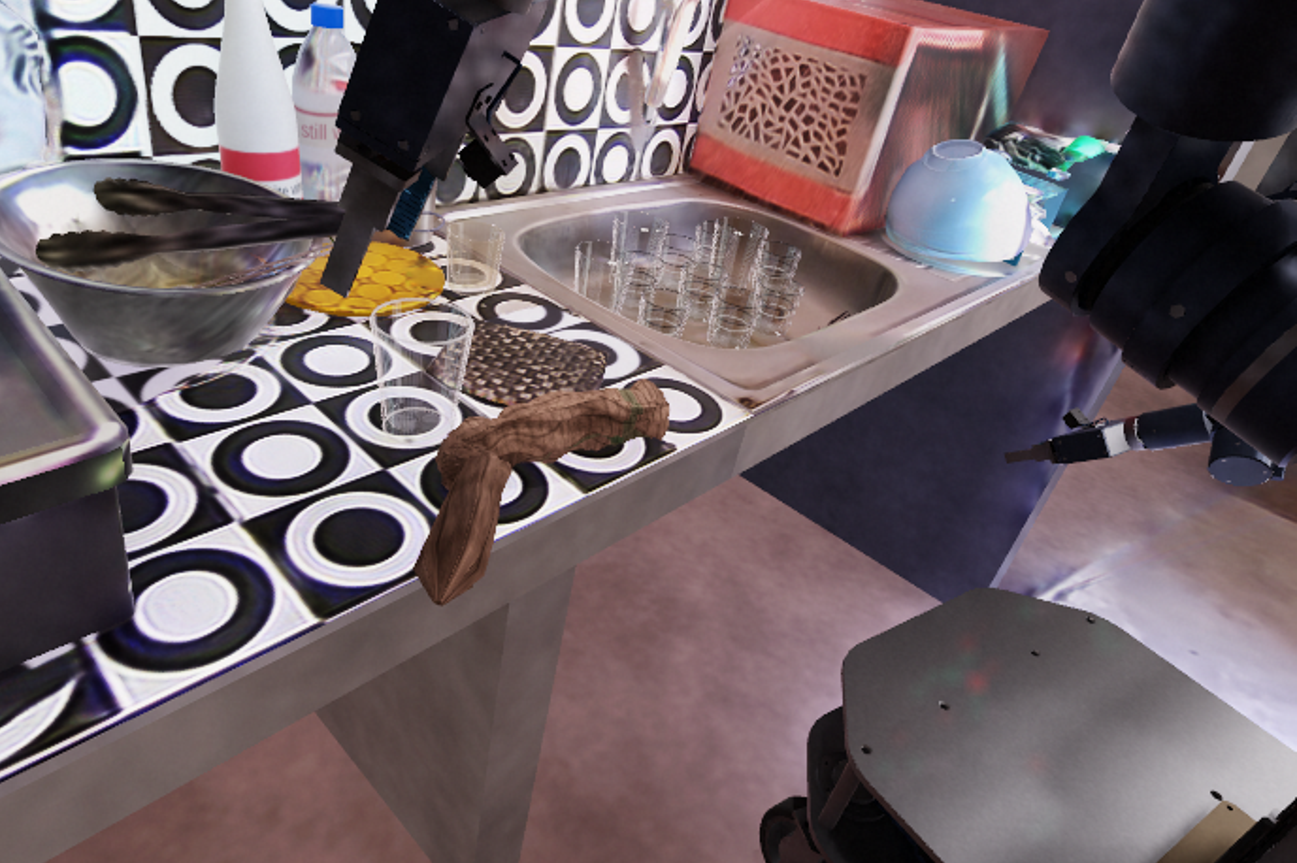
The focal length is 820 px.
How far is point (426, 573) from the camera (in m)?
0.458
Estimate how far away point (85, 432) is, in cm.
36.9
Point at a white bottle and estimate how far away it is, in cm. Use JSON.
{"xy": [268, 132], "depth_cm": 74.0}
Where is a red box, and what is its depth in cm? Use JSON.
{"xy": [817, 76], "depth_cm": 111.2}
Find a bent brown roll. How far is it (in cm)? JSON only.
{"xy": [566, 415], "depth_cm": 55.6}
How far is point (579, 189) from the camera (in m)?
1.153
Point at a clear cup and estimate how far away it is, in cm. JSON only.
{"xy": [436, 334], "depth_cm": 59.7}
